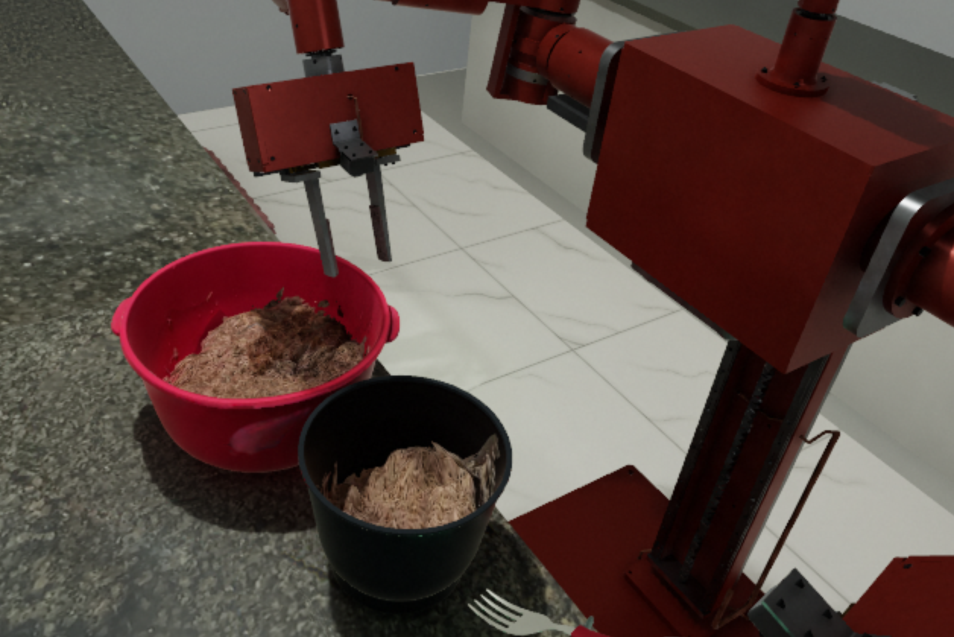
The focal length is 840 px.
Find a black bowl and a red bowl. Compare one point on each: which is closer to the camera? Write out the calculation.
Black bowl: pixel (356, 415), depth ≈ 86.5 cm
Red bowl: pixel (181, 295), depth ≈ 102.7 cm
Comparison: 86.5 < 102.7
Closer: black bowl
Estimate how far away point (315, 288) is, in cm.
107.4
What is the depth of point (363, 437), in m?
0.884
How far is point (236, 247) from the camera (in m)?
1.046
